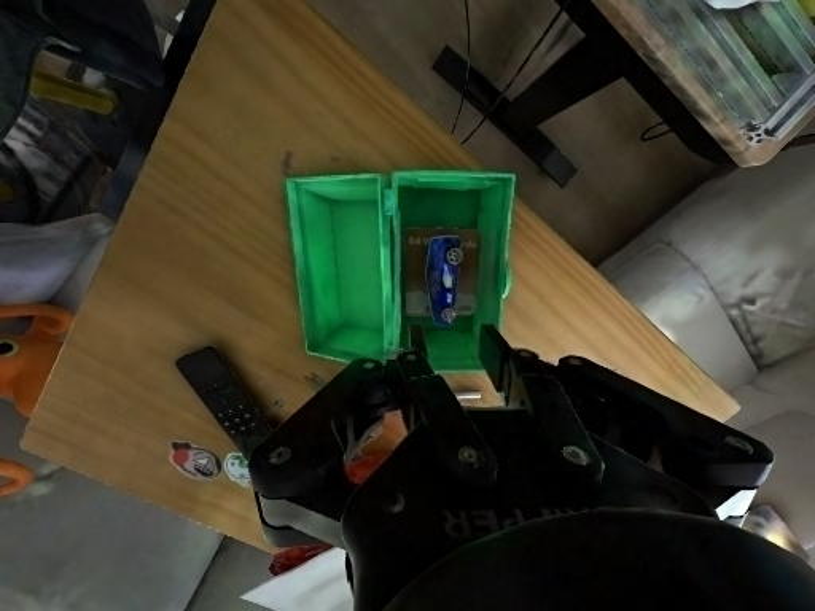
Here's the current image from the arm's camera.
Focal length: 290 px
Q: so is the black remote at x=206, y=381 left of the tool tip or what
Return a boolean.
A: True
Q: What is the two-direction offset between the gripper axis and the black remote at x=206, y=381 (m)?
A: Left 0.214 m, down 0.082 m
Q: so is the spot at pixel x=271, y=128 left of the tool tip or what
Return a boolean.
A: True
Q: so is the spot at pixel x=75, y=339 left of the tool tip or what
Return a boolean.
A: True
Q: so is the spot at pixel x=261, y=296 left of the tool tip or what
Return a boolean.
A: True
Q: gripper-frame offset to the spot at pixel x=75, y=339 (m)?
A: Left 0.330 m, down 0.041 m, forward 0.094 m
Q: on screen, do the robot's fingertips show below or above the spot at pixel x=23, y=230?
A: Below
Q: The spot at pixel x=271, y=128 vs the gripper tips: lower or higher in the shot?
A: Higher
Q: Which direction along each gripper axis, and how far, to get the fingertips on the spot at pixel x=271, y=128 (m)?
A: Left 0.125 m, up 0.131 m, forward 0.094 m
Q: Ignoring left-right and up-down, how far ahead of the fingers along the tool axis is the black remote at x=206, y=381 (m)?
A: 0.086 m
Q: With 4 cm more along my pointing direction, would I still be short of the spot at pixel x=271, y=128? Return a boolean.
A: True
